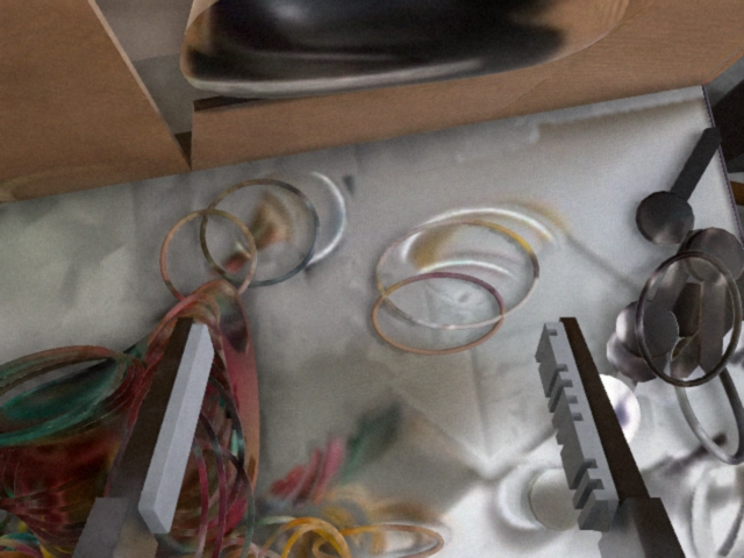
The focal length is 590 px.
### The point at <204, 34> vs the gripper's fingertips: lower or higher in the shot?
higher

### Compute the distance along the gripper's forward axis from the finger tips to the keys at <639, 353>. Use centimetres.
1.7 cm

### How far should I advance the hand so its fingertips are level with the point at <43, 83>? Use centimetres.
2.4 cm

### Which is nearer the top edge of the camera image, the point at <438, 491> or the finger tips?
the finger tips

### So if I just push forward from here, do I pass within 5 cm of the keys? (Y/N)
N

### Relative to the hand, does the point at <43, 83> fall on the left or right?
left

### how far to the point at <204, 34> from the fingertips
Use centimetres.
7.4 cm

